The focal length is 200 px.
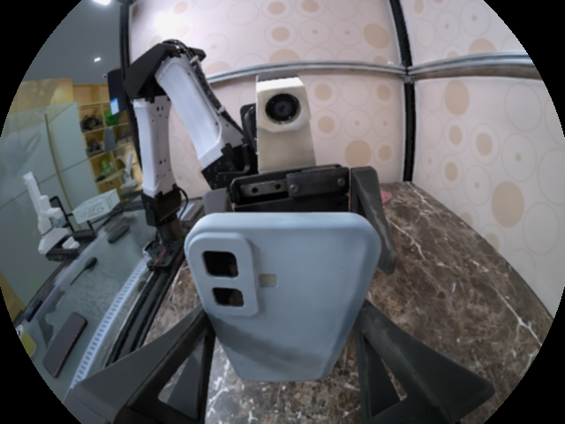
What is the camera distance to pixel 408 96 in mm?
531

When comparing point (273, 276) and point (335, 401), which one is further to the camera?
point (335, 401)

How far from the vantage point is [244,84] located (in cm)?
55.4

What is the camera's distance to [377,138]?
638mm

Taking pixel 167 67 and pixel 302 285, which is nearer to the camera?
pixel 302 285

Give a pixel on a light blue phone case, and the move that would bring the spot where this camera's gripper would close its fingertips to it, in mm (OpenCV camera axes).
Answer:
(277, 340), offset (-3, 18, -1)

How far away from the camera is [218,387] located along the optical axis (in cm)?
17.0

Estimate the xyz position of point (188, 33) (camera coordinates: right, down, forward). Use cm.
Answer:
(-32.5, -61.8, 44.5)

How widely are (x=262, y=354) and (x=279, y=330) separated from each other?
32 millimetres

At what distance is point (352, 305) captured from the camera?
0.080m

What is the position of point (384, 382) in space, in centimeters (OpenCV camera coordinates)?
(4.7, 7.8, 6.0)

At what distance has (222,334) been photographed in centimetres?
9.0

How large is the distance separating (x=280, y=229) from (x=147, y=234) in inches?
24.26

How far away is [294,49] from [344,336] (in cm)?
71.6

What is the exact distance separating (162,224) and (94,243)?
44.0 centimetres

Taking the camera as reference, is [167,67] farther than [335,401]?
Yes

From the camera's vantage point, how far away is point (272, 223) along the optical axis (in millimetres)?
63

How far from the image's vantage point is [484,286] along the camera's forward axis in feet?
0.685
